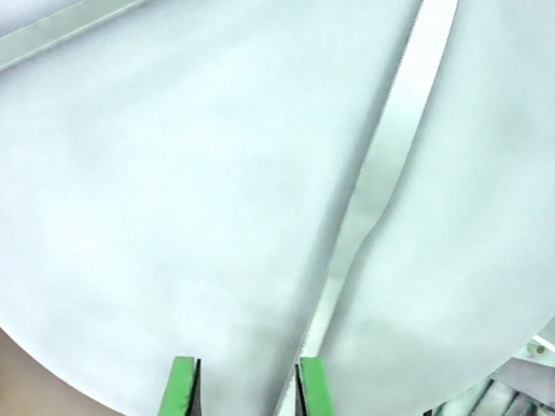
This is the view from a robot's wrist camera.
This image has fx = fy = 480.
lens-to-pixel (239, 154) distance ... 6.8 inches.
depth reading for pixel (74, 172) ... 6.4 inches.
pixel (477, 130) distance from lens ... 7.5 inches.
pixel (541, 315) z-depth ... 7.7 inches.
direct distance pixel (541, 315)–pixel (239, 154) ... 5.4 inches.
